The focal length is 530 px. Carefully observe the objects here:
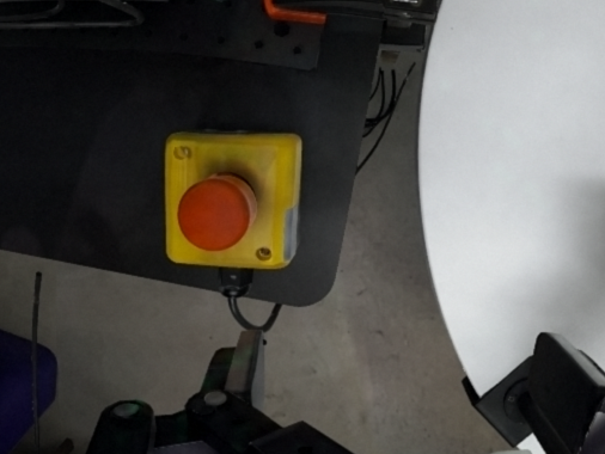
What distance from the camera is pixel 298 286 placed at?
36.8cm

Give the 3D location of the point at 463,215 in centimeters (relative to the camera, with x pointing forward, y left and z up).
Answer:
(49.5, -15.4, 1.3)

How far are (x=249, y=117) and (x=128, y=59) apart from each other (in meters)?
0.10

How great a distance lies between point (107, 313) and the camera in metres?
1.28

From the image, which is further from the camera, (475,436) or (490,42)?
(475,436)

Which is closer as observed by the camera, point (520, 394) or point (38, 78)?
point (38, 78)

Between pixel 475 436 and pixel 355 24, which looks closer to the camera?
pixel 355 24

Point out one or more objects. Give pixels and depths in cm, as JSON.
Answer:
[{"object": "emergency stop button", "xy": [222, 200], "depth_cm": 25.8}]

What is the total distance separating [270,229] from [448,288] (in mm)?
263

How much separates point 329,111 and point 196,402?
10.64 inches

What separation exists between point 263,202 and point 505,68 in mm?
307

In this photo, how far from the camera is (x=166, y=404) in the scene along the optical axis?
1308mm

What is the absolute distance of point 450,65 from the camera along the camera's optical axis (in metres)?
0.48

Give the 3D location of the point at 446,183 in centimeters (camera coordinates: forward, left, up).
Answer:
(49.3, -13.6, 4.3)

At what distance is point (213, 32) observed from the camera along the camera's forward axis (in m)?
0.34

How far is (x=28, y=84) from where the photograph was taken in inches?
14.22

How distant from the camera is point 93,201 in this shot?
37.1cm

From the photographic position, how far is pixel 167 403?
4.289ft
